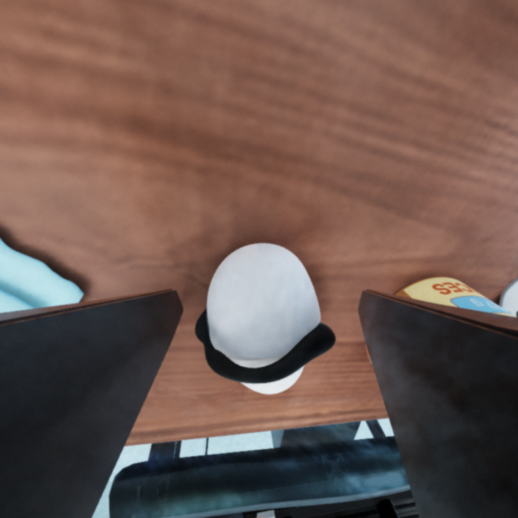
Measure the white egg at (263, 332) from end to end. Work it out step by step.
Actual span ~ 5.0 cm
Opposite edges: (229, 254), (288, 388)
Span in the image = sqrt((288 - 229)**2 + (388 - 254)**2) = 146 px
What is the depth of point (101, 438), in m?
0.062
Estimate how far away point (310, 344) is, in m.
0.075
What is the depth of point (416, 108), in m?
0.099
